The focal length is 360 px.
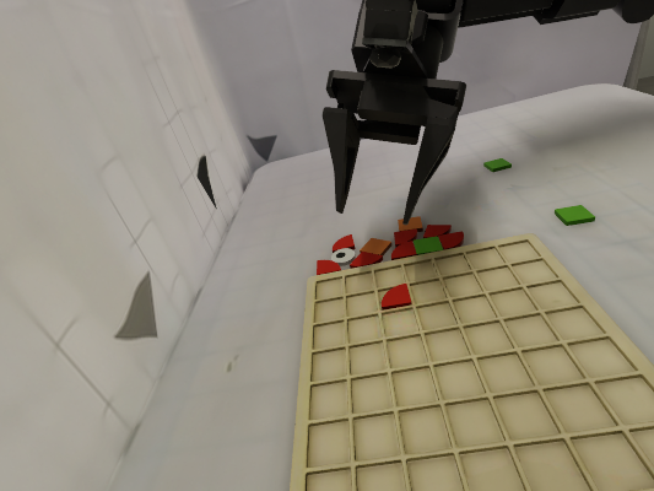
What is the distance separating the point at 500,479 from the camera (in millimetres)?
182

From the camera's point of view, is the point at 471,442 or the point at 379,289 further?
the point at 379,289

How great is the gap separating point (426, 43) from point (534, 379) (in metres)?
0.241

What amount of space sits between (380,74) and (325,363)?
0.216 metres

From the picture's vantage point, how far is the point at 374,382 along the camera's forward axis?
24.4 centimetres

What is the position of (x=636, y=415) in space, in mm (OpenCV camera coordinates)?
(164, 90, 191)

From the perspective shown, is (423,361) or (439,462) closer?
(439,462)

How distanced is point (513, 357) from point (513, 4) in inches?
12.76

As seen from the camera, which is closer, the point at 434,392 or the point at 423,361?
the point at 434,392

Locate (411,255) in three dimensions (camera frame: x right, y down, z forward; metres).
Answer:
(0.082, 0.010, 0.348)

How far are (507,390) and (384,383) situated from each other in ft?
0.243

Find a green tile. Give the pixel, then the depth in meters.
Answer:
(578, 210), 0.345 meters

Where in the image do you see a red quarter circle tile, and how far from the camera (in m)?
[403, 298], 0.297 m

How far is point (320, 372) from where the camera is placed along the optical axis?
26.2cm

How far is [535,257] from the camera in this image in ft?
1.013

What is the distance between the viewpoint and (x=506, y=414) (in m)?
0.207

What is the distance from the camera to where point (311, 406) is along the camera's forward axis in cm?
24.0

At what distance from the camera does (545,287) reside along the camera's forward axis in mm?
278

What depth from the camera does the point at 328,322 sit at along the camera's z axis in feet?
0.980
